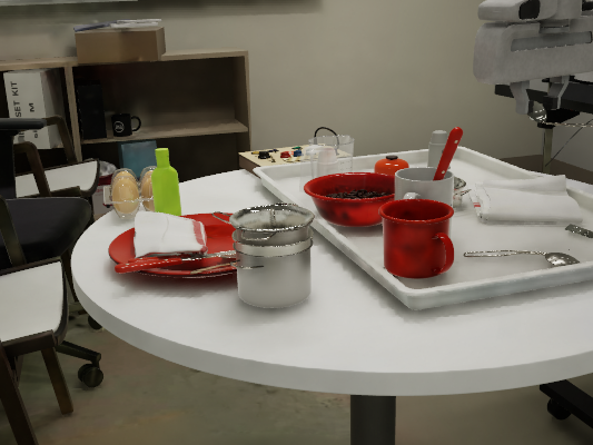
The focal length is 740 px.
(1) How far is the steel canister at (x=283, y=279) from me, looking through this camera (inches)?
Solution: 33.3 inches
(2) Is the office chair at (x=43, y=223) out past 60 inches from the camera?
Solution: Yes
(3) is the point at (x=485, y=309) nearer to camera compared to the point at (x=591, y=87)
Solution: Yes
